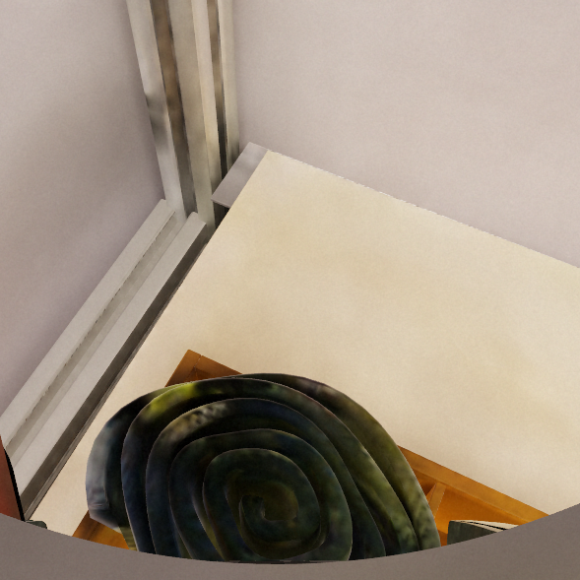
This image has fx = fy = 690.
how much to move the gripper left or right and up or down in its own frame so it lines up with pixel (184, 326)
It's 1.2 inches left and 1.3 inches down in the gripper's frame.

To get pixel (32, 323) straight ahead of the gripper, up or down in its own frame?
In the end effector's frame, the vertical direction toward pixel (32, 323) is down.

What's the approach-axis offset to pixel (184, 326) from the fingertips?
5.4 inches forward.

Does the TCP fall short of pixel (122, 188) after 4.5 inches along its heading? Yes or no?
yes

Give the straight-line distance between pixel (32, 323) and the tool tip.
Looks like 7.7 inches.

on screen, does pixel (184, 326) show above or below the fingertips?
Pixel (184, 326) appears above the fingertips in the shot.

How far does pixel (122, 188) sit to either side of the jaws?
For pixel (122, 188): 2.7 inches left.

